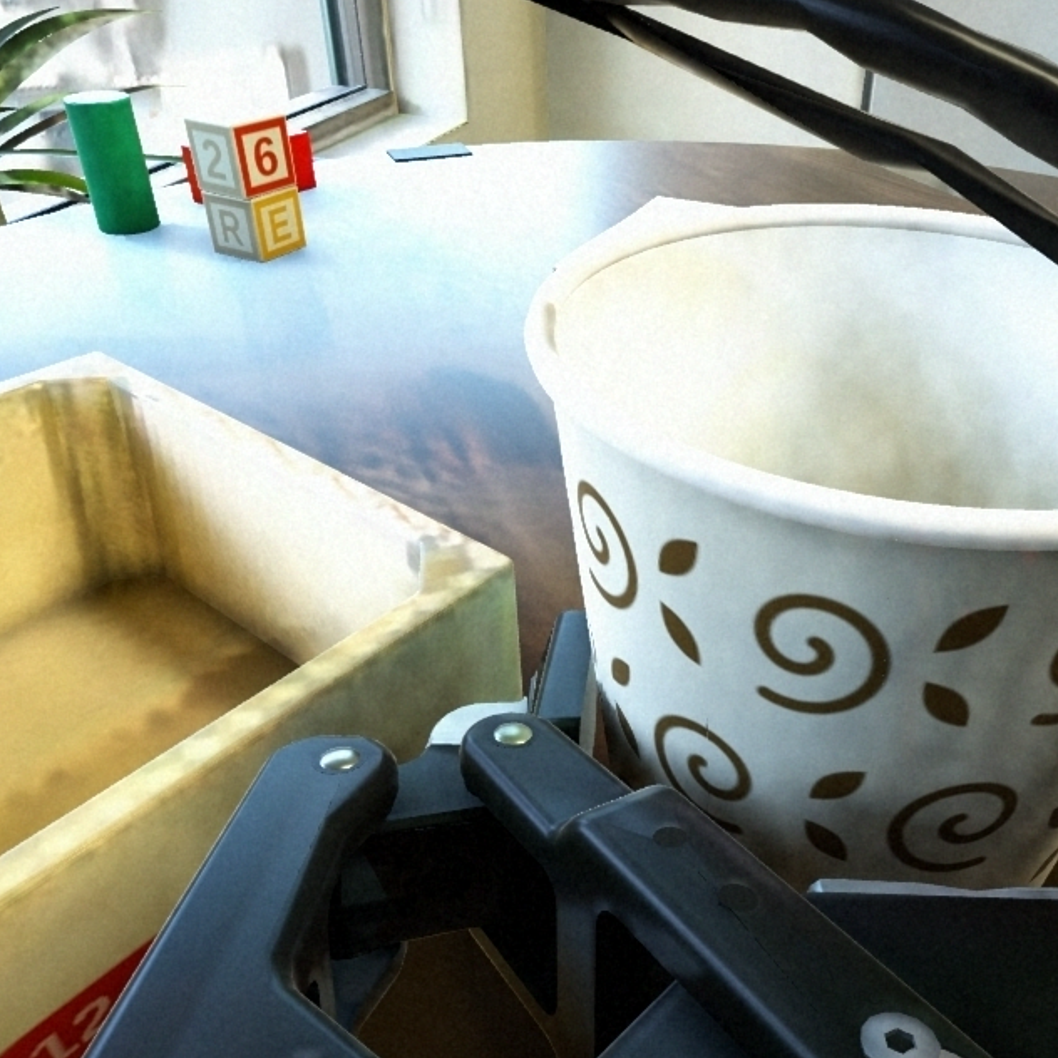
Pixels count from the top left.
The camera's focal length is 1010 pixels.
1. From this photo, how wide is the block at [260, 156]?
Around 4.2 centimeters, I'd say.
